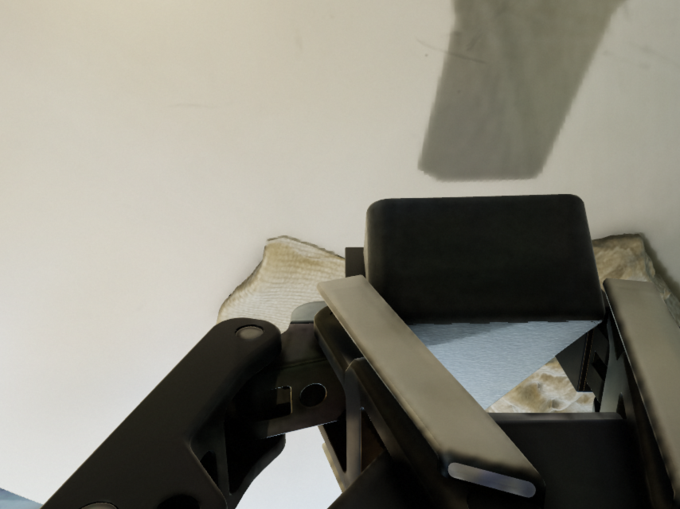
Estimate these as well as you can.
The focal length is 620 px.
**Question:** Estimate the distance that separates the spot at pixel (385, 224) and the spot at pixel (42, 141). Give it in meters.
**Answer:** Estimated: 0.221 metres.

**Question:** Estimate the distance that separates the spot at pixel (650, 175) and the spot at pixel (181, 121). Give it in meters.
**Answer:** Estimated: 0.233 metres.

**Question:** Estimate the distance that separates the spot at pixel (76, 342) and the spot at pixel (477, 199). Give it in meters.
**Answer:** Estimated: 0.344 metres.

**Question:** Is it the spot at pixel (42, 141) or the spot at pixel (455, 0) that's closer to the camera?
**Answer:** It's the spot at pixel (455, 0).

